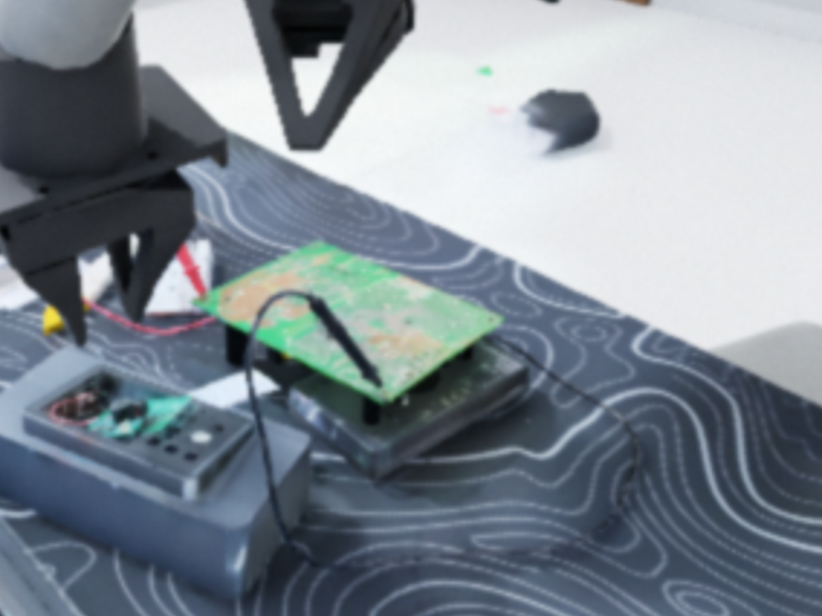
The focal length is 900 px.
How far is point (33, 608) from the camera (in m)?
0.35
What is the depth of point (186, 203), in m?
0.34
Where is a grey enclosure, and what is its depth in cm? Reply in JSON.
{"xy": [151, 513], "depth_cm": 38.9}
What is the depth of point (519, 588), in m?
0.41
